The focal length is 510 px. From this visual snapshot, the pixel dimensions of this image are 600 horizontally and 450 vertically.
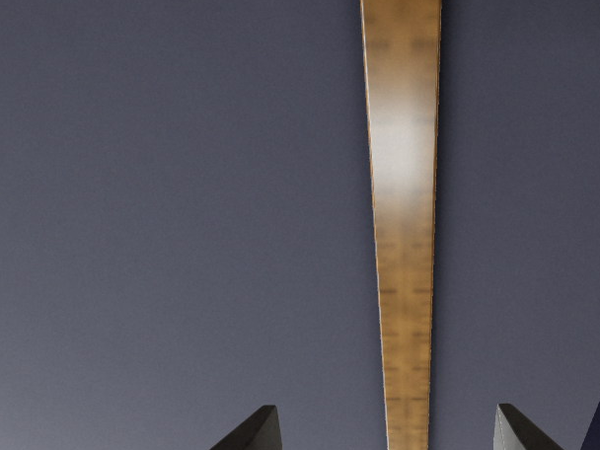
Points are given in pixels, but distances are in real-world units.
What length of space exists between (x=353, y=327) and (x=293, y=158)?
9.0 cm

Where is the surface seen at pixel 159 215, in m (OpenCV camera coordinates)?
(-0.053, -0.003, 0.213)

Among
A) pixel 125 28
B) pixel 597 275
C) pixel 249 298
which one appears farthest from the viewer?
pixel 249 298

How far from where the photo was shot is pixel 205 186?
201 mm

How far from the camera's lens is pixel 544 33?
0.149m

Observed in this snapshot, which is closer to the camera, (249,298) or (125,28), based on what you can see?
(125,28)

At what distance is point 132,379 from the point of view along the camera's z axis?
0.282m

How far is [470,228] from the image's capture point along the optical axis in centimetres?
19.3

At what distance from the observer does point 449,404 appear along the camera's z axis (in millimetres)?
260

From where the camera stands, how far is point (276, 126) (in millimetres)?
182

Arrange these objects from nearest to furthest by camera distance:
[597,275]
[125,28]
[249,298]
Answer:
[125,28], [597,275], [249,298]

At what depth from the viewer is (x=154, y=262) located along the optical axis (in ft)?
0.750

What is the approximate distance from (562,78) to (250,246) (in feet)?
0.430

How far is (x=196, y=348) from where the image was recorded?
260 millimetres

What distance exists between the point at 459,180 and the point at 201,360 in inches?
6.26

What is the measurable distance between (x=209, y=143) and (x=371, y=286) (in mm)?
88

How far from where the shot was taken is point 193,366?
0.268m

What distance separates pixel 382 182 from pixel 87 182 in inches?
4.37

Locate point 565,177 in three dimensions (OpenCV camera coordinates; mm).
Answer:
(96, -17, 174)

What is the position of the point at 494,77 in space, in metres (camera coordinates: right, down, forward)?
(0.063, -0.047, 0.159)

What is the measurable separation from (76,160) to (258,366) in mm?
126
